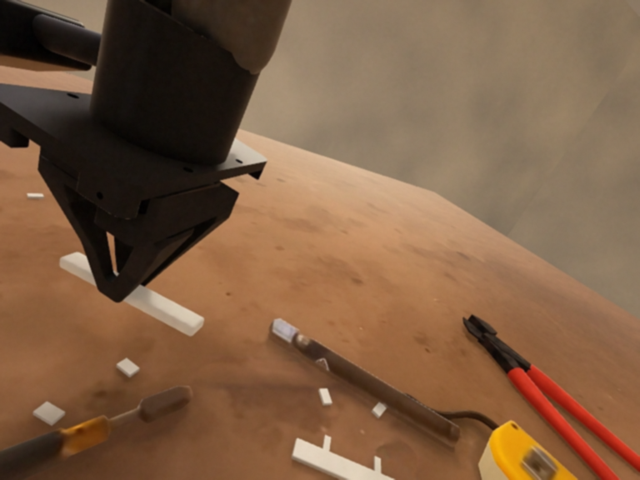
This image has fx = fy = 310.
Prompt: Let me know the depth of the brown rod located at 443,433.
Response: About 227 mm.

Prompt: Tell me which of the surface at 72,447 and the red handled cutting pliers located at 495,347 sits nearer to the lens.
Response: The surface at 72,447.

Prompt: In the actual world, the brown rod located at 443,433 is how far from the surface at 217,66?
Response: About 268 mm.

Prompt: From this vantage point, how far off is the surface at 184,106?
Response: About 113 mm.

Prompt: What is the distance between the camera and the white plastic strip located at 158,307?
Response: About 174 mm.

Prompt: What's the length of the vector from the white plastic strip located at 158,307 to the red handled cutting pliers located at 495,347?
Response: About 358 mm.

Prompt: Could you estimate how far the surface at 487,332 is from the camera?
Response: About 379 mm.

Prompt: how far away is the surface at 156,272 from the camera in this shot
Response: About 178 mm.

